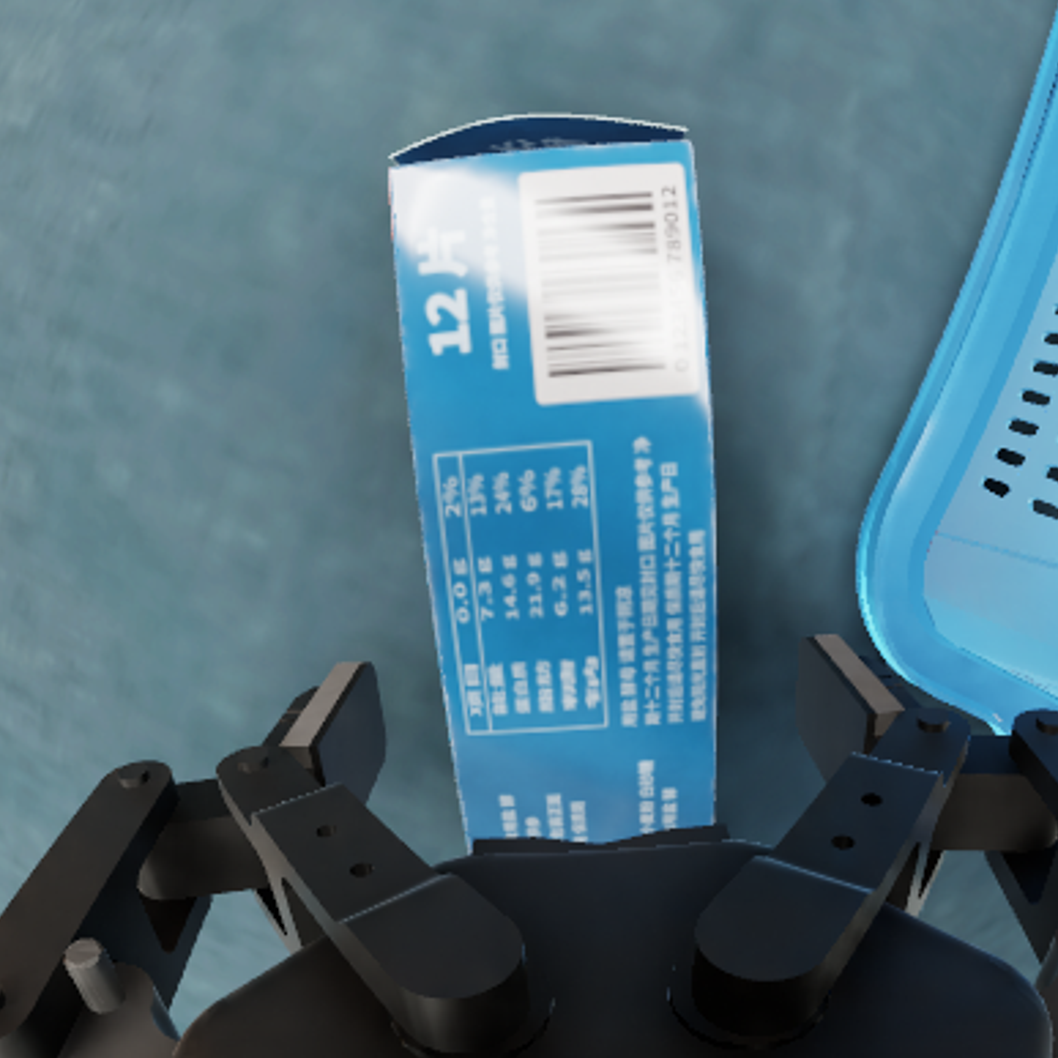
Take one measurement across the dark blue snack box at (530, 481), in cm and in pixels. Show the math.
Physical span ≈ 4.7 cm
Opposite edges: (416, 491), (713, 466)
Span in pixels = √((713 − 416)² + (491 − 466)²) = 298 px
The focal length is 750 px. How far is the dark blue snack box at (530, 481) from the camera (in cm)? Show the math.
Distance from the camera = focal length × physical span ÷ span in pixels = 750 × 4.7 ÷ 298 = 11.8 cm
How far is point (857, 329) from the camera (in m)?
0.159
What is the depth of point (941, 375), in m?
0.153
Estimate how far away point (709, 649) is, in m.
0.123
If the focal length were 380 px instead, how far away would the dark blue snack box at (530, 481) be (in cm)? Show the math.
Distance from the camera = focal length × physical span ÷ span in pixels = 380 × 4.7 ÷ 298 = 6.0 cm
